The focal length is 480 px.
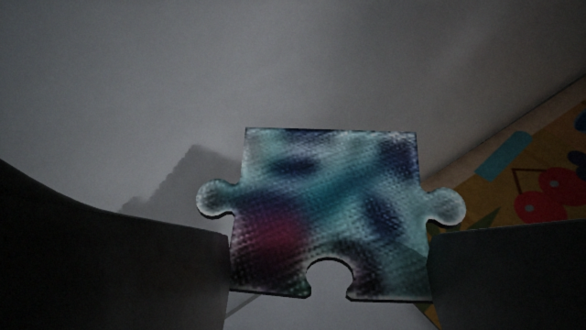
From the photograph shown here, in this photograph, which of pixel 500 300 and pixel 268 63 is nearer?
pixel 500 300

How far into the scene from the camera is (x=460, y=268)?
0.084 metres

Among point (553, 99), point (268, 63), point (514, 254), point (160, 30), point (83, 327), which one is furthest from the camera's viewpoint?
point (553, 99)

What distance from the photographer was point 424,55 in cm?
19.9

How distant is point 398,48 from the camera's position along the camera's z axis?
18.5cm

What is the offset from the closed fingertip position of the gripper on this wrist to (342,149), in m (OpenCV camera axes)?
(0.006, -0.023, 0.023)

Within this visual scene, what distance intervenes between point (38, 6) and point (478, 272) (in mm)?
99

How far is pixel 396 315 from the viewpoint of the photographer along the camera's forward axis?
0.225m

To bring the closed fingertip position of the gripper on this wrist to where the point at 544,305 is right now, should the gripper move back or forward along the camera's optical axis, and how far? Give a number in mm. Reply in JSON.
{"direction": "back", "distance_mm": 45}

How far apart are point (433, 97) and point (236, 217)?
0.477 feet

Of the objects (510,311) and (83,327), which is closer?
(83,327)

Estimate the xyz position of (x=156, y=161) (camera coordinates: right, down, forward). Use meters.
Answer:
(-0.041, -0.001, 0.144)

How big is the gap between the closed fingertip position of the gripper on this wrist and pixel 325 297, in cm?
13.8

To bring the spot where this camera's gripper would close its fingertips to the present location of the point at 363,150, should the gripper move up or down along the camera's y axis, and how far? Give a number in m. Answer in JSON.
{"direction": "up", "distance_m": 0.023}

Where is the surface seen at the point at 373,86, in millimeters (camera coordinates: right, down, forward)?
(32, -31, 190)

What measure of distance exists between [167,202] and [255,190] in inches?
2.02

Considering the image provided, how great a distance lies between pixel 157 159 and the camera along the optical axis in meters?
0.143

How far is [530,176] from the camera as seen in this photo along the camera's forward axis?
277mm

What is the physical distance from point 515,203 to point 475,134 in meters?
0.048

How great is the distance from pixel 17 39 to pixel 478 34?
0.611 feet

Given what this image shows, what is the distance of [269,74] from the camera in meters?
0.151

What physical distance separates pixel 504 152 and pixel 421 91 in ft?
0.347

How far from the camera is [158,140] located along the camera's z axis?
139 millimetres

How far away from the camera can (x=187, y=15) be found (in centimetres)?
12.0

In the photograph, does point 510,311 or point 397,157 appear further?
point 397,157

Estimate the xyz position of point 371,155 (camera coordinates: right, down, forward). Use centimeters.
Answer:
(2.0, -0.3, 12.4)

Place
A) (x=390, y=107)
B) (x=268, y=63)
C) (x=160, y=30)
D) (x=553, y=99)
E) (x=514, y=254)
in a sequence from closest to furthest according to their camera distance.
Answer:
1. (x=514, y=254)
2. (x=160, y=30)
3. (x=268, y=63)
4. (x=390, y=107)
5. (x=553, y=99)
